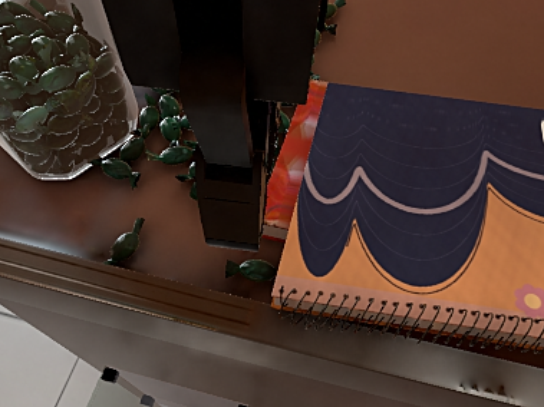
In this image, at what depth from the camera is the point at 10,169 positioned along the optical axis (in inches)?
14.62

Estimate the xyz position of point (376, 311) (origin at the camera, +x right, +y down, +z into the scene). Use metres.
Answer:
(0.066, 0.068, 0.258)

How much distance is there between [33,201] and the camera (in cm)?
35.3

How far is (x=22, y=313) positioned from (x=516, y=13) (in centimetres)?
65.5

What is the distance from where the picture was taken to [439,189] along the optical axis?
0.31 metres

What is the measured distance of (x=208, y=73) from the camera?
123 millimetres

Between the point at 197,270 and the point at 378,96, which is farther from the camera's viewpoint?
the point at 378,96

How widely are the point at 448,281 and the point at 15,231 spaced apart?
32.7 cm

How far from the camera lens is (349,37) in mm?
483

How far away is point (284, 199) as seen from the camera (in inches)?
13.12

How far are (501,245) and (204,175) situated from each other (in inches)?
8.65

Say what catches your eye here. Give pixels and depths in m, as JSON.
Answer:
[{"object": "spiral notebook", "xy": [441, 240], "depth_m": 0.290}]

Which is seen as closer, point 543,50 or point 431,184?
point 431,184

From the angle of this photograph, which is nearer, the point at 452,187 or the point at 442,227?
the point at 442,227

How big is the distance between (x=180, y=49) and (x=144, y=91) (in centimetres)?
32.9

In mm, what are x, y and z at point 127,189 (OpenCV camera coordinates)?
(-122, -10, 362)

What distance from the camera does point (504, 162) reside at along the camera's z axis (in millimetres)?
331

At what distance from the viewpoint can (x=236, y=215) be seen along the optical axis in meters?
0.18
